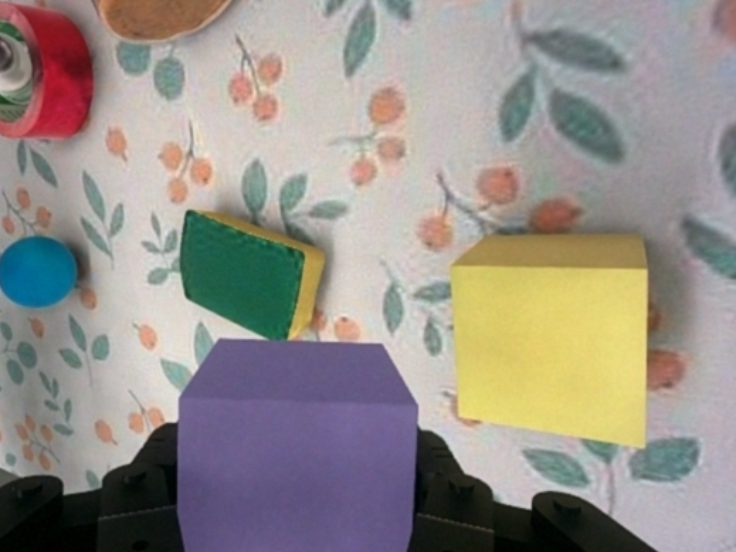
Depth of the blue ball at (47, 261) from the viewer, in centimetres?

Approx. 39.9 cm

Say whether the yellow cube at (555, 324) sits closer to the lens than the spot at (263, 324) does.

Yep

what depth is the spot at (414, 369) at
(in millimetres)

Approx. 327 mm

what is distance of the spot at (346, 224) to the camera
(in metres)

Approx. 0.319 m

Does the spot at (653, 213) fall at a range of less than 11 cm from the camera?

Nope

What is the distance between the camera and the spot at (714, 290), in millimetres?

Approx. 255 mm

